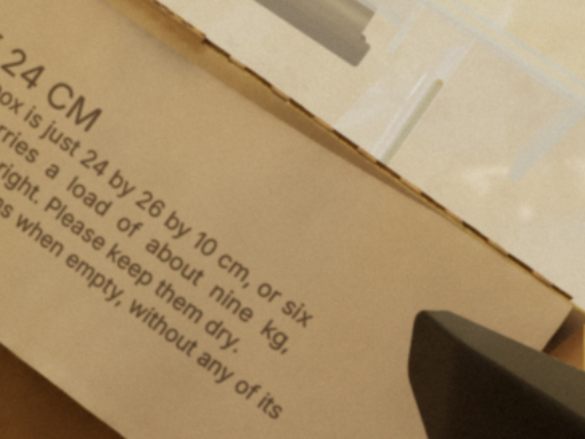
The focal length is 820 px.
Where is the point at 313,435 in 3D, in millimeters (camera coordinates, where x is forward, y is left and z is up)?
(207, -4, -53)

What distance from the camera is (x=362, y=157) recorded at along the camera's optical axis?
203 millimetres

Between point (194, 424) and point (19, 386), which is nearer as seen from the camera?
point (194, 424)

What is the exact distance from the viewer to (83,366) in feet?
0.662

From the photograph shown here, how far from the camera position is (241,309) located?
20.4cm

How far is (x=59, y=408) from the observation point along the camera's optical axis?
0.242 metres

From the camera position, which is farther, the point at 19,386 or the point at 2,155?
the point at 19,386

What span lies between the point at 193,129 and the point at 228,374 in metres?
0.061

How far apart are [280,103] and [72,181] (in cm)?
5.5

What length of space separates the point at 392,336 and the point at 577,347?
0.041 m

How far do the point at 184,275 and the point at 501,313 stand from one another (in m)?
0.076

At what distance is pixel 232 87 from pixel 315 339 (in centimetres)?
6.5

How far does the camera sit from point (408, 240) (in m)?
0.206

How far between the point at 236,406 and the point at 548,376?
12.2 centimetres

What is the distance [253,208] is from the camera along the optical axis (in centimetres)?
20.2

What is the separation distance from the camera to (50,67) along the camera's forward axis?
0.196 meters

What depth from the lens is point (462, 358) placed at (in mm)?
102

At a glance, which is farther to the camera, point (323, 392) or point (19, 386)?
point (19, 386)

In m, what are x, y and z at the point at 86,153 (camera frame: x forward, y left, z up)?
(0.198, 0.051, 0.016)

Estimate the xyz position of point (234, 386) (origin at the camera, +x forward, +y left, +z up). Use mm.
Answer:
(205, 15, -41)

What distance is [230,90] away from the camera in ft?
0.657
